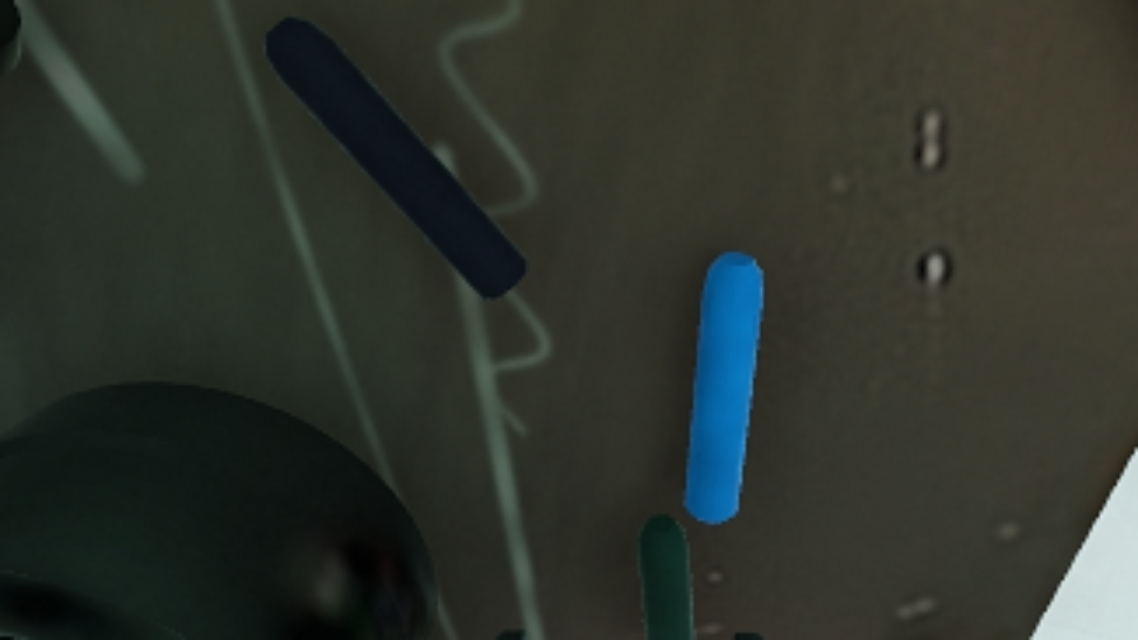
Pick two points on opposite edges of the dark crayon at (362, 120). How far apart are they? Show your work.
True size: about 3.4 cm
Opposite edges: (274, 24), (514, 285)
Size in the image = sqrt((514 - 274)^2 + (285 - 24)^2) = 355 px
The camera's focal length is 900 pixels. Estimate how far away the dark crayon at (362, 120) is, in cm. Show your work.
Distance = focal length * true size / size in the image = 900 * 3.4 / 355 = 8.6 cm
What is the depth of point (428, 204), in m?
0.092
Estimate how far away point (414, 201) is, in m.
0.092
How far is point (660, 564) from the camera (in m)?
0.113
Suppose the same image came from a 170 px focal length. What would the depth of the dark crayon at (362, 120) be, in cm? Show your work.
Distance = focal length * true size / size in the image = 170 * 3.4 / 355 = 1.6 cm
